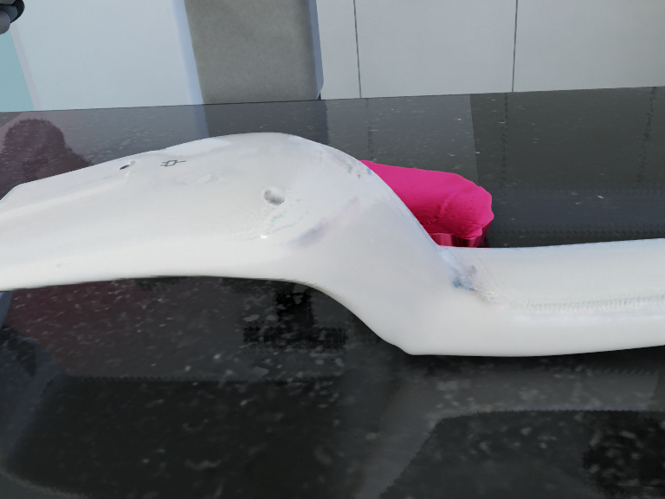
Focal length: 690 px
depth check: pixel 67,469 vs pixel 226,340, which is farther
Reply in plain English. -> Pixel 226,340 is further.
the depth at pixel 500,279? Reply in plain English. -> Its depth is about 38.8 cm.
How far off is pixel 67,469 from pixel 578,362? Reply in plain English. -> Best guess: 28.2 cm.
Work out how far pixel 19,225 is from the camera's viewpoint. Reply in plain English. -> It's roughly 37.4 cm from the lens.
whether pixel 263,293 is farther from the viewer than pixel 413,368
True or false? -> true
